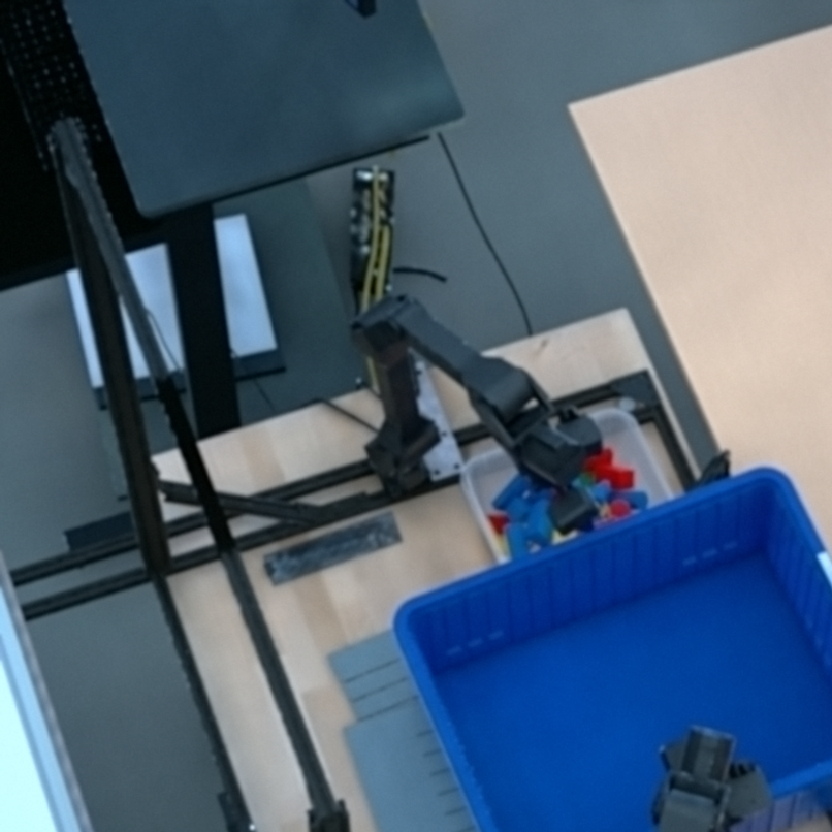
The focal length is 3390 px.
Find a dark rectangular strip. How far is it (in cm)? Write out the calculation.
Pixel: (306, 557)
Edge pixels: (266, 571), (397, 526)
Size in the image = sqrt((397 - 266)**2 + (571 - 526)**2) = 139 px
Physical size ~ 19.3 cm
Depth = focal length * physical size / size in the image = 3390 * 19.3 / 139 = 470.7 cm
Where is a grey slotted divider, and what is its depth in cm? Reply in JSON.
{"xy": [408, 811], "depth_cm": 451.7}
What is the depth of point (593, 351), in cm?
485.2
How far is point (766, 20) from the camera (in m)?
6.115
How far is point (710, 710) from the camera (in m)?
4.572
